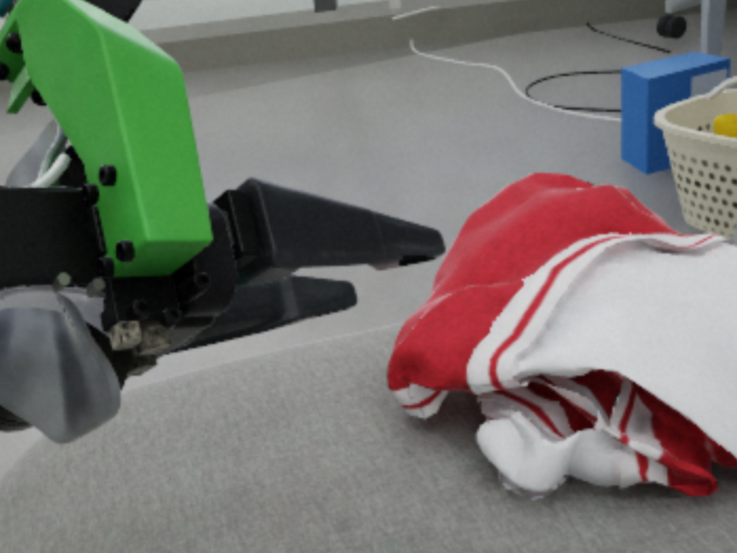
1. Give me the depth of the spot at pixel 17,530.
17 inches
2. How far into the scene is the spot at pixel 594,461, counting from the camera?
15 inches
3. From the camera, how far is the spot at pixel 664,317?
15 inches
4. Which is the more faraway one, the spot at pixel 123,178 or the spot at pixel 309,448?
The spot at pixel 309,448
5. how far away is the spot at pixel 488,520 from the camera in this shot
14 inches
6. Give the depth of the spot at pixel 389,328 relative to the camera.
22 inches
